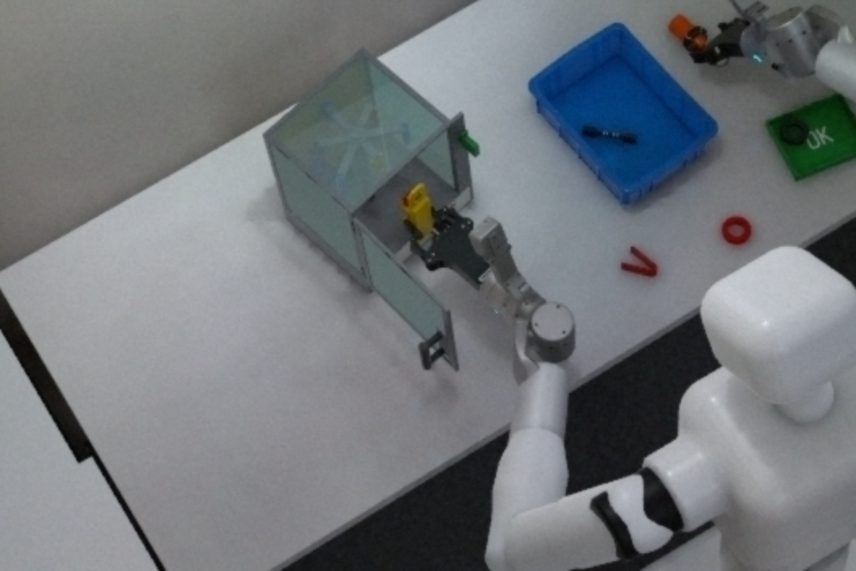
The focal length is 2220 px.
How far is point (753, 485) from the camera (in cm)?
252.5
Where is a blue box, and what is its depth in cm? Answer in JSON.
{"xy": [594, 70], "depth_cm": 337.0}
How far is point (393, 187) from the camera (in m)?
3.248
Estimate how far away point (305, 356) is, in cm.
318.5
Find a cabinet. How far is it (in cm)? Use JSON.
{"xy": [388, 150], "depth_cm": 304.3}
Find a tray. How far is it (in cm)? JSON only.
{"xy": [837, 117], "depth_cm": 330.0}
